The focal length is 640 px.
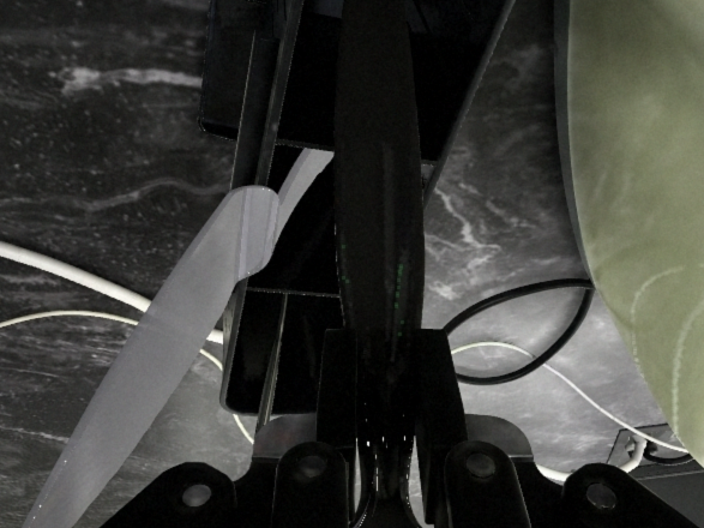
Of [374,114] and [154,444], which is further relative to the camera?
[154,444]

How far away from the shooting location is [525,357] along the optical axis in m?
0.505

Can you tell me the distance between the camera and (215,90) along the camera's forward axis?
1.000 ft

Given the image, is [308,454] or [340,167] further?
[340,167]

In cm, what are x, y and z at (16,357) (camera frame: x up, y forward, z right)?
(-6.5, 44.9, -23.5)

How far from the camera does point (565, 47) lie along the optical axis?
28.3cm

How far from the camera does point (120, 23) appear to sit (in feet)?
0.931

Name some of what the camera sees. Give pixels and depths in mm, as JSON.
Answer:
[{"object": "thick white power cable", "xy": [66, 273], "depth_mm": 382}, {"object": "black power cord", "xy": [533, 289], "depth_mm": 416}]

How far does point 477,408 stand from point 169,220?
1.059 ft

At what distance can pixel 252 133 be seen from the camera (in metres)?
0.221

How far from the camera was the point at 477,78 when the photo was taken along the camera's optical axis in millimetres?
194

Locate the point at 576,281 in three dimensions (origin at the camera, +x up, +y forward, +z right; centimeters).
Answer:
(-1.1, 42.3, 14.9)

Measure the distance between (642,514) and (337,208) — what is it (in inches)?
3.81

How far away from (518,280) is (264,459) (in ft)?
1.139

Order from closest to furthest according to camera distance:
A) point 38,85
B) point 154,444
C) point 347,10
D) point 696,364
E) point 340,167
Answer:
point 340,167 < point 347,10 < point 696,364 < point 38,85 < point 154,444

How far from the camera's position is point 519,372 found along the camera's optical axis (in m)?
0.501

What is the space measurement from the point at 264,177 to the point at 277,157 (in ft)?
0.352

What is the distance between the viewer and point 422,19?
243 millimetres
